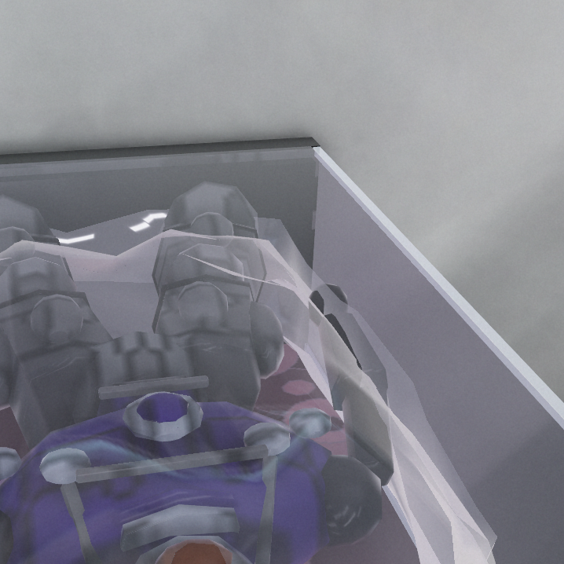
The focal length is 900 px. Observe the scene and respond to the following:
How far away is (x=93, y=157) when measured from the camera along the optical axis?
163 millimetres

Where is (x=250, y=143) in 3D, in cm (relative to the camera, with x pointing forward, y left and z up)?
(17.4, 0.6, 2.7)

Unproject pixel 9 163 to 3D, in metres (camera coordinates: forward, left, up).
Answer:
(0.159, 0.049, 0.021)

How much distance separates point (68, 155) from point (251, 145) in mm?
34

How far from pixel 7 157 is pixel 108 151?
18mm

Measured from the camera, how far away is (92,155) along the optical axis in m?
0.164

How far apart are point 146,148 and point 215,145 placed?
0.013 m

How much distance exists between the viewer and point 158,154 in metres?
0.166

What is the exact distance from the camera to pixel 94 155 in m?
0.164

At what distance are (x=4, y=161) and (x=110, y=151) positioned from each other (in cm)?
1.9

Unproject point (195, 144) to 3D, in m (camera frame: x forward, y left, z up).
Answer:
(0.172, 0.016, 0.026)

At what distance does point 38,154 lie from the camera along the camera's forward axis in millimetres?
164

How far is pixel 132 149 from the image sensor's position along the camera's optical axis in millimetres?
168

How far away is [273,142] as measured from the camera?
0.174 meters

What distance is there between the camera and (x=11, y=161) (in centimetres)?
16.0

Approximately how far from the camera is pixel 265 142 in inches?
6.86

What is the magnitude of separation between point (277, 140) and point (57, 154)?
42mm
